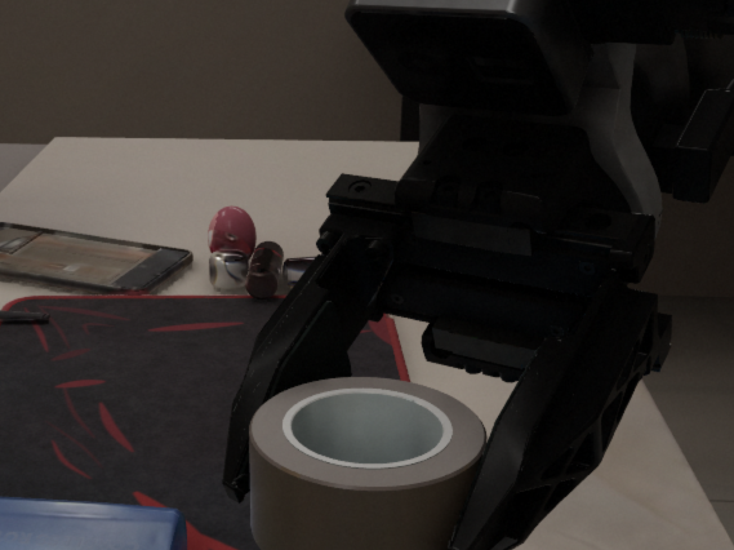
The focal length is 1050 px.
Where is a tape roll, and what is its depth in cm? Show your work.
Position in the image: (404, 487)
Opposite edges: (250, 484), (470, 484)
Span in pixels = 470 - 250 = 220 px
Actual span ≈ 4.4 cm
Depth = focal length · actual span / span in pixels = 1050 · 4.4 / 220 = 21.0 cm
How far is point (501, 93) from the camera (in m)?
0.23
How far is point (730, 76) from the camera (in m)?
0.29
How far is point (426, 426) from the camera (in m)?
0.23
